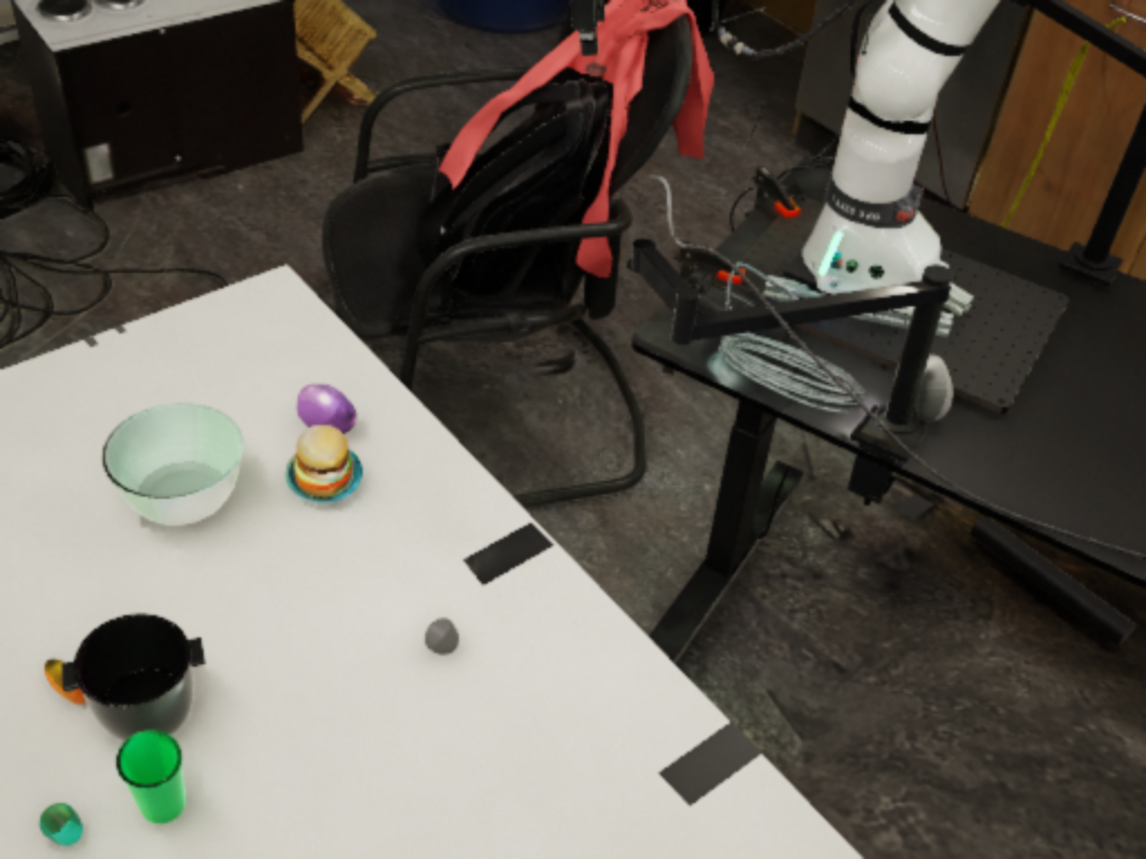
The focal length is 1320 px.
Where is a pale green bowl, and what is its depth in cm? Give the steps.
Location: (182, 479)
Edges: (102, 464), (239, 464)
Span in pixels = 239 − 102 = 137 px
Actual span ≈ 15.9 cm
Distance from the camera = focal length × actual span ÷ span in pixels = 1320 × 15.9 ÷ 137 = 153.2 cm
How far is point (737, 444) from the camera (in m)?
2.280
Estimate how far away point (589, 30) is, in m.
1.626
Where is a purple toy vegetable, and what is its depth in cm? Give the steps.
Location: (323, 412)
Edges: (297, 401), (355, 412)
Span in pixels = √((355 − 297)² + (412 − 401)²) = 59 px
Actual span ≈ 7.4 cm
Distance from the camera = focal length × actual span ÷ span in pixels = 1320 × 7.4 ÷ 59 = 165.6 cm
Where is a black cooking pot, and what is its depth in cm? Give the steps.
Location: (139, 647)
Edges: (94, 628), (187, 717)
Span in pixels = √((187 − 94)² + (717 − 628)²) = 129 px
Actual span ≈ 13.4 cm
Distance from the camera = focal length × actual span ÷ span in pixels = 1320 × 13.4 ÷ 129 = 137.1 cm
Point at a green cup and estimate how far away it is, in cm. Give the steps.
Location: (160, 797)
Edges: (147, 729), (153, 823)
Span in pixels = √((153 − 147)² + (823 − 729)²) = 94 px
Actual span ≈ 9.4 cm
Distance from the camera = focal length × actual span ÷ span in pixels = 1320 × 9.4 ÷ 94 = 132.0 cm
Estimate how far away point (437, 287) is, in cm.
245.4
